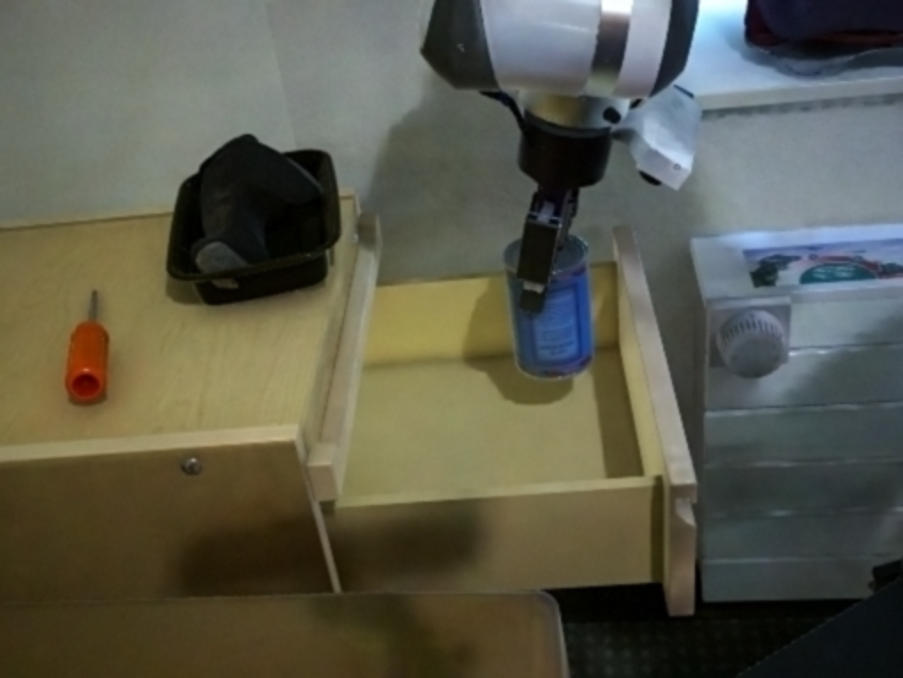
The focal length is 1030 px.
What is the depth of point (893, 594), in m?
0.541
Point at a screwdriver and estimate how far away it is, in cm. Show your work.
Position in the image: (92, 345)
Endpoints: (70, 344), (109, 346)
Size in the image = √((109 - 70)² + (346 - 344)²) = 39 px
Actual size ≈ 3.0 cm
Depth = focal length · actual size / size in the image = 1030 · 3.0 / 39 = 79.2 cm
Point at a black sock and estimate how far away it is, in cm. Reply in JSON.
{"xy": [258, 186], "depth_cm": 91.9}
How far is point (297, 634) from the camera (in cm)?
61.8
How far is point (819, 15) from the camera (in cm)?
100.5
